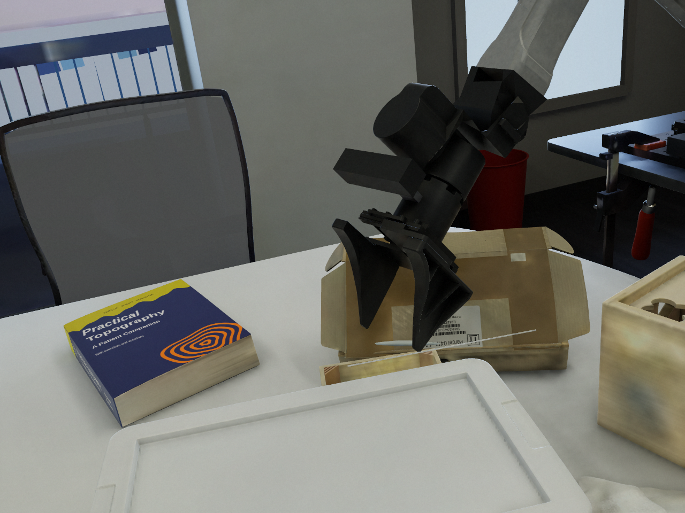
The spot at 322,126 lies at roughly 240 centimeters from the camera.
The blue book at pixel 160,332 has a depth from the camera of 86 centimeters.
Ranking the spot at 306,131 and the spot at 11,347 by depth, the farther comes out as the spot at 306,131.
